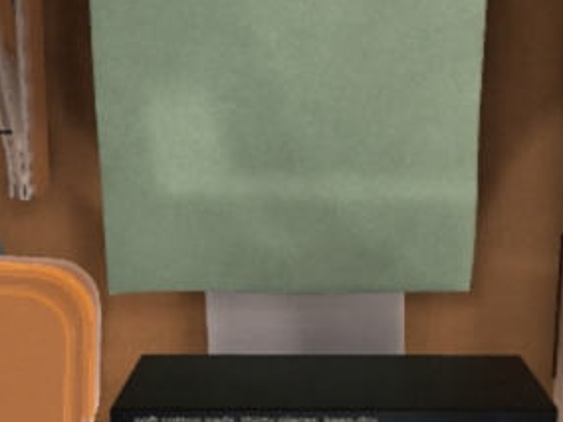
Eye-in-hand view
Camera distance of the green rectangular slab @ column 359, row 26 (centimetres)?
12.1 centimetres
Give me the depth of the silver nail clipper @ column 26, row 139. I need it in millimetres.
142 millimetres
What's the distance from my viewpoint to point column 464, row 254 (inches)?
5.2 inches
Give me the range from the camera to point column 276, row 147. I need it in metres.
0.128 metres
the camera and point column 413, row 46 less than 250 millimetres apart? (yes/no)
yes
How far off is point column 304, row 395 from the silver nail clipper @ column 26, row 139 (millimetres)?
78 millimetres
